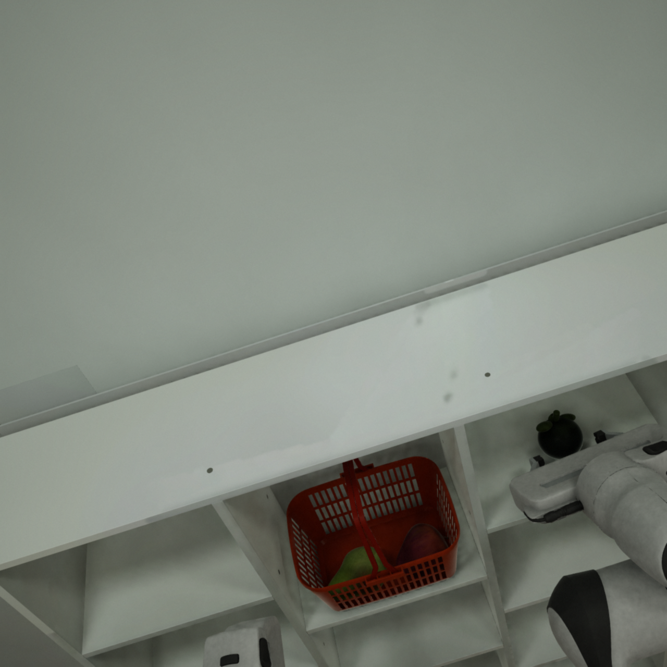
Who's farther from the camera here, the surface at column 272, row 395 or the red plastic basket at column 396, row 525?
The red plastic basket at column 396, row 525

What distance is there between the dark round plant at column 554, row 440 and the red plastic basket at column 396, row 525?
289mm

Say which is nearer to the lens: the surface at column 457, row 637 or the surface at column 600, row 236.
The surface at column 600, row 236

